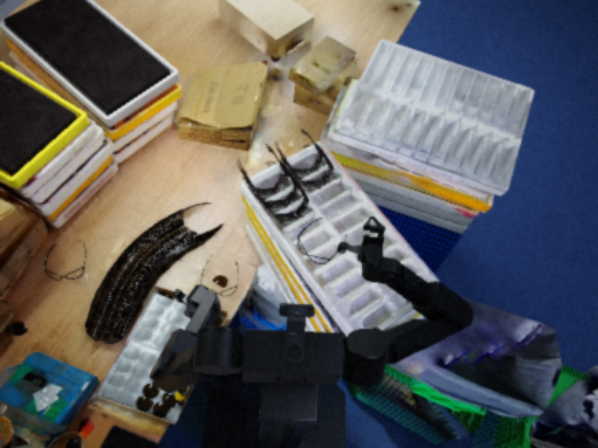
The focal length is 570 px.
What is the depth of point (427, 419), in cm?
247.1
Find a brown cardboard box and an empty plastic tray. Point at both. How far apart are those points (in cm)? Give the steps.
Brown cardboard box: pixel (229, 108), depth ≈ 253.9 cm
Empty plastic tray: pixel (412, 130), depth ≈ 222.5 cm
Gap across the image ≈ 79.3 cm
Depth gap = 253.9 − 222.5 = 31.4 cm
Straight-line distance = √(gap across the image² + depth gap²) = √(79.3² + 31.4²) = 85.3 cm
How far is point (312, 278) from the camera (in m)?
1.87
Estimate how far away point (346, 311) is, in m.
1.88
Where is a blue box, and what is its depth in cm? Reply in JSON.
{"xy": [22, 387], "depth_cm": 183.0}
